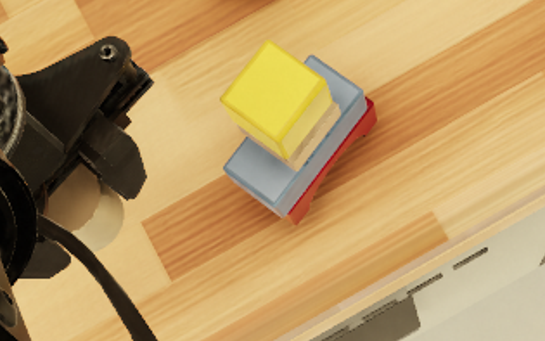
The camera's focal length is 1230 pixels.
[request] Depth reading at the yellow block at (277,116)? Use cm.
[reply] 44.8 cm.
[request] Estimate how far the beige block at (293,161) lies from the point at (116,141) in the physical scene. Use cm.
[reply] 9.7 cm.
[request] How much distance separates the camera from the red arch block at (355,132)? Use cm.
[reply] 52.3 cm.
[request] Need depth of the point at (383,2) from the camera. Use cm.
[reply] 55.8 cm.
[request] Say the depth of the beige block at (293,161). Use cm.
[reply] 47.4 cm.
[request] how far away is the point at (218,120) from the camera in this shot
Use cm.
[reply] 55.8 cm.
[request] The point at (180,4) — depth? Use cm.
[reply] 57.2 cm.
